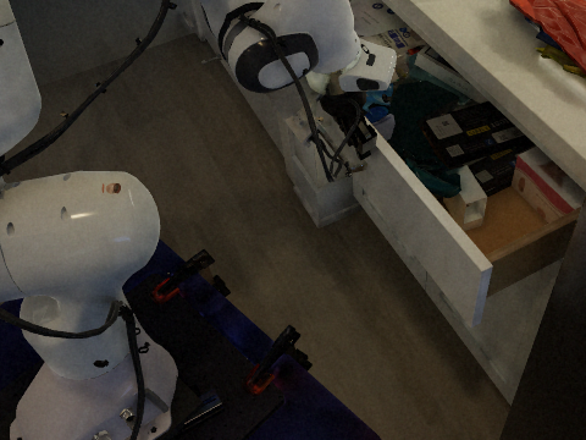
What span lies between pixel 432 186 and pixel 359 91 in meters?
0.208

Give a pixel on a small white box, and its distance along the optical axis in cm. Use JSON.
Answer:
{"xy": [476, 204], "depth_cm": 106.7}

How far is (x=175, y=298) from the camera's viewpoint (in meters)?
1.021

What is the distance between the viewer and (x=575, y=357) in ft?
3.023

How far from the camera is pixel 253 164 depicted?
2247 millimetres

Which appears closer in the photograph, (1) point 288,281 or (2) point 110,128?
(1) point 288,281

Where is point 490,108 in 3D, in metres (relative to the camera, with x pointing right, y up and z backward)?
(0.351, 0.199, -1.159)

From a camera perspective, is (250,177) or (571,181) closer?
(571,181)

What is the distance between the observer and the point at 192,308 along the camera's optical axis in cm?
100.6

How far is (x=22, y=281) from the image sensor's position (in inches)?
23.77

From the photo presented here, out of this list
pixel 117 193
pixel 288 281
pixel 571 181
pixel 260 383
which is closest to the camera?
pixel 117 193

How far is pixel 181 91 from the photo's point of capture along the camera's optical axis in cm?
253.1

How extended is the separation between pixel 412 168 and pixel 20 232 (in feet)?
2.086

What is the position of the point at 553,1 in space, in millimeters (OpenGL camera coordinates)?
(427, 358, -1065)

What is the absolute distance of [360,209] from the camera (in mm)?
2068

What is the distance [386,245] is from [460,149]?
2.935ft

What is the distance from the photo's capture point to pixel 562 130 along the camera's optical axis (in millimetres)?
924

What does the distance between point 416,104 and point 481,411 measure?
2.773ft
